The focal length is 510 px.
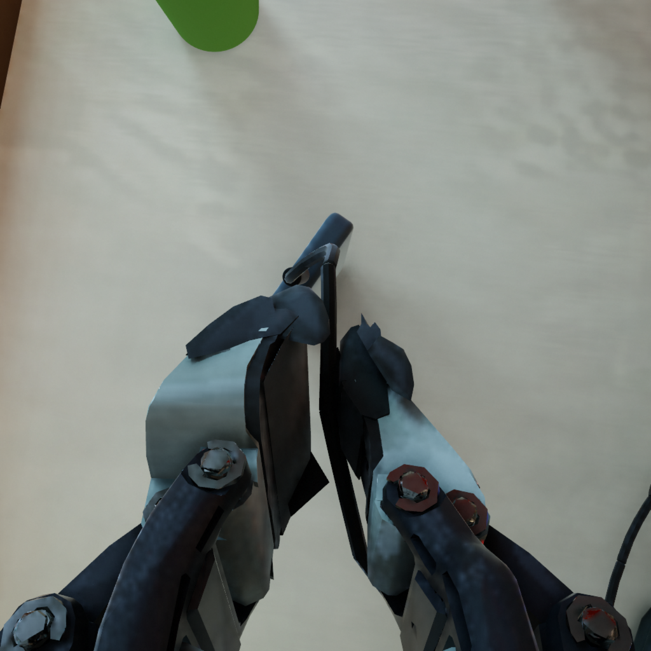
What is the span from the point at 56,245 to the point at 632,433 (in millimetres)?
369

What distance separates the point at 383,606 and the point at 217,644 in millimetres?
242

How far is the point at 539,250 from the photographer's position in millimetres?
311

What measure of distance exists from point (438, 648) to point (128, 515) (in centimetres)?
26.9

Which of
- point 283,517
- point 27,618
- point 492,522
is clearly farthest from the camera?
point 492,522

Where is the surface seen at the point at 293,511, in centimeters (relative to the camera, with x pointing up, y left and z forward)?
(-4.4, 0.8, 12.0)

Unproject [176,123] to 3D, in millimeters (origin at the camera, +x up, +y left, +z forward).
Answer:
(130, 96, 325)

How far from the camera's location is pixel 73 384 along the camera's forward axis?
308 mm

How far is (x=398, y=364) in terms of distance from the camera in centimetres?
10.9

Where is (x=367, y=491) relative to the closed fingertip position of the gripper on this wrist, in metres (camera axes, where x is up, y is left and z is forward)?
(-0.030, -0.008, -0.026)

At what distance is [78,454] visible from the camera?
304 mm

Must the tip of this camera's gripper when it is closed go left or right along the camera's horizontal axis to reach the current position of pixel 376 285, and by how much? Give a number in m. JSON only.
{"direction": "right", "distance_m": 0.030}

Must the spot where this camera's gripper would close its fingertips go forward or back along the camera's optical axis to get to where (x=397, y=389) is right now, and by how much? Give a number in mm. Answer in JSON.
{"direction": "back", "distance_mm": 29}

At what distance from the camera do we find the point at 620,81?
1.054ft

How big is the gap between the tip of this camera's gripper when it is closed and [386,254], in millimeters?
190

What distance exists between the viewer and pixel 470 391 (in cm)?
30.3

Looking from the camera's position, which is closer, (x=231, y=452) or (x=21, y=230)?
(x=231, y=452)

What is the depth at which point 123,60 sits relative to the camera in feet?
1.084

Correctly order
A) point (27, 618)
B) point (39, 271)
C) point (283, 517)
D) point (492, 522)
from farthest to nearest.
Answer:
point (39, 271), point (492, 522), point (283, 517), point (27, 618)

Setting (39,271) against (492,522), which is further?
(39,271)

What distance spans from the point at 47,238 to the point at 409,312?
0.760 ft

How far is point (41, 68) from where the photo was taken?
33.1cm

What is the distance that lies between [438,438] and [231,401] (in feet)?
0.142

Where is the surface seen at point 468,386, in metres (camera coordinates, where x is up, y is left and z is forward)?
(-0.037, -0.086, 0.303)

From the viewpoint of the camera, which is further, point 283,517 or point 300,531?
point 300,531

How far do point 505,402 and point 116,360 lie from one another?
0.236 metres

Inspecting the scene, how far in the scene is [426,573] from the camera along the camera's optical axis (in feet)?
0.248
